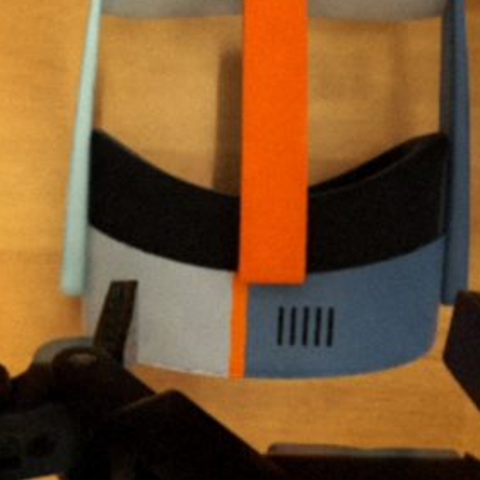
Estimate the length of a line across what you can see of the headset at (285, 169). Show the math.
True size ≈ 16.5 cm
Edges: (68, 169), (469, 169)
Size in the image = 469 - 68 = 401 px
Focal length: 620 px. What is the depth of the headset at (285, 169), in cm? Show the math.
Distance from the camera = focal length * true size / size in the image = 620 * 16.5 / 401 = 25.5 cm
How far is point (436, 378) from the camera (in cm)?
34.3
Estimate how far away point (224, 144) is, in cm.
32.8
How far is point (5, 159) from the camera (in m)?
0.334
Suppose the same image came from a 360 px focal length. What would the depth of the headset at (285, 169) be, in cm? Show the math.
Distance from the camera = focal length * true size / size in the image = 360 * 16.5 / 401 = 14.8 cm
